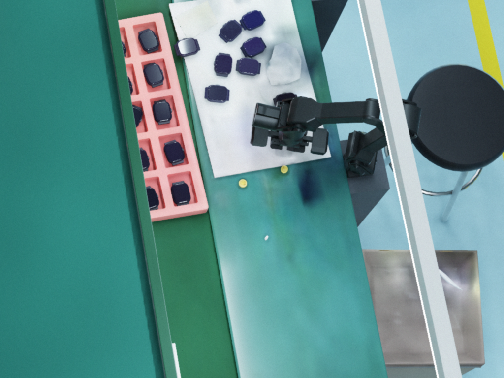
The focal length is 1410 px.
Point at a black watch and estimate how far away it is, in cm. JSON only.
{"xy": [158, 107], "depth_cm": 347.8}
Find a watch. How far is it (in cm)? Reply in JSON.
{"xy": [185, 47], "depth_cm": 352.7}
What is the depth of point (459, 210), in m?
4.33
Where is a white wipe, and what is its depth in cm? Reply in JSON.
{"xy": [289, 66], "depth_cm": 355.7}
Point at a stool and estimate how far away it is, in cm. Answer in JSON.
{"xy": [449, 112], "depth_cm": 390.3}
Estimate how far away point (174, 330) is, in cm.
335.9
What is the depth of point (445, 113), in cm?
390.1
